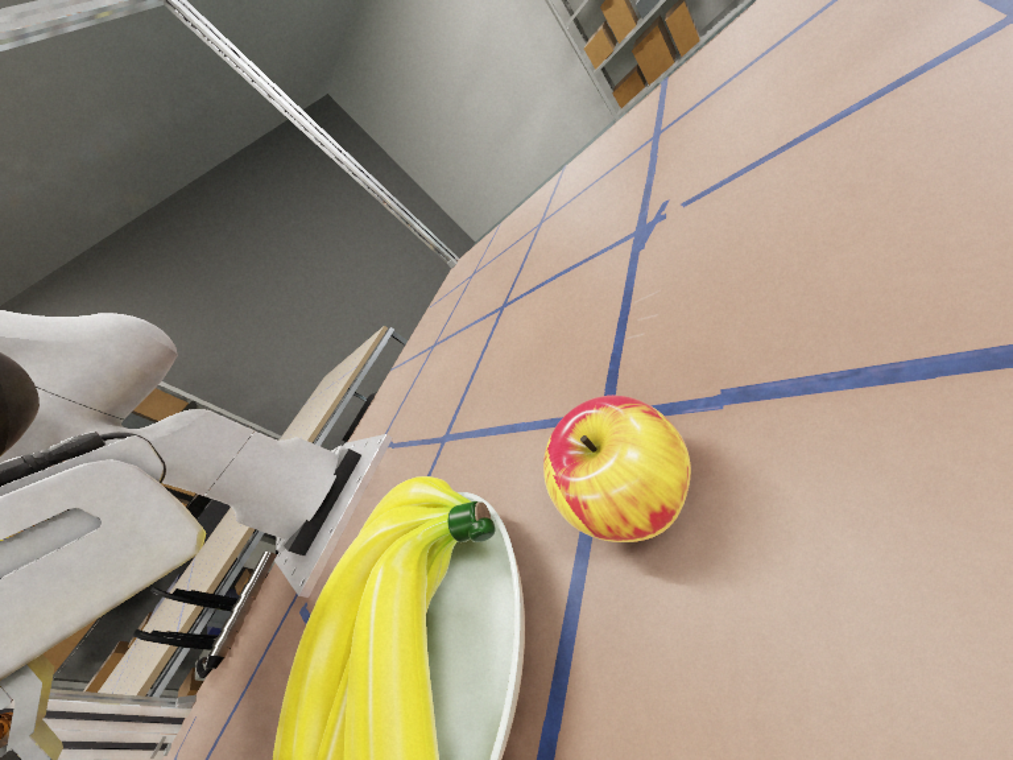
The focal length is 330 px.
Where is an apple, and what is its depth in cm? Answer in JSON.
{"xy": [625, 476], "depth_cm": 14.4}
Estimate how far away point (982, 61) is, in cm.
19.7
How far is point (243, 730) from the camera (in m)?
0.377
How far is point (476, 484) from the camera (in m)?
0.321
